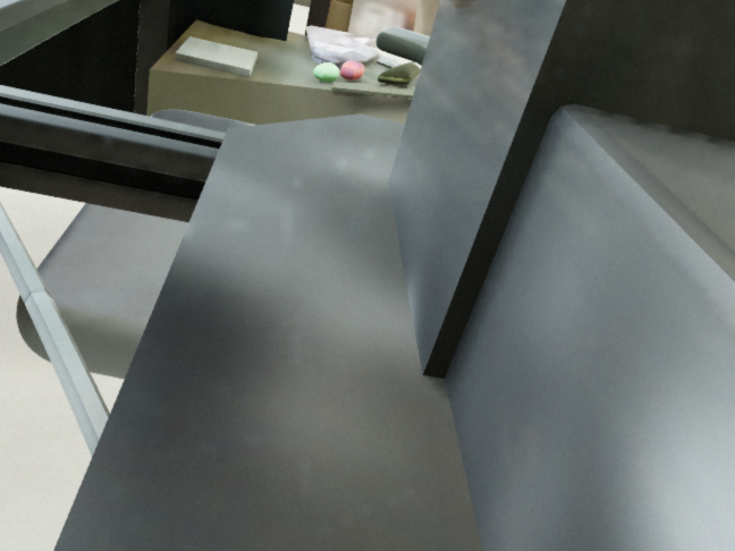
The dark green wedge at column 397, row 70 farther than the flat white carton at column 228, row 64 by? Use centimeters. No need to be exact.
About 15 centimetres
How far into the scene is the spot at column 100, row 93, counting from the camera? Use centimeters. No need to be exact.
About 123 centimetres
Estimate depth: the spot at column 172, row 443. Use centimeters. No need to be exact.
About 7 centimetres
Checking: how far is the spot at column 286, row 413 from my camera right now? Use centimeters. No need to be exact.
About 8 centimetres
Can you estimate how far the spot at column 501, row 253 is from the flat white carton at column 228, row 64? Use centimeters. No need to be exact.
About 93 centimetres
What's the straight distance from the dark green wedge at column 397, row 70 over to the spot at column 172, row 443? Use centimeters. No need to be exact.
About 107 centimetres
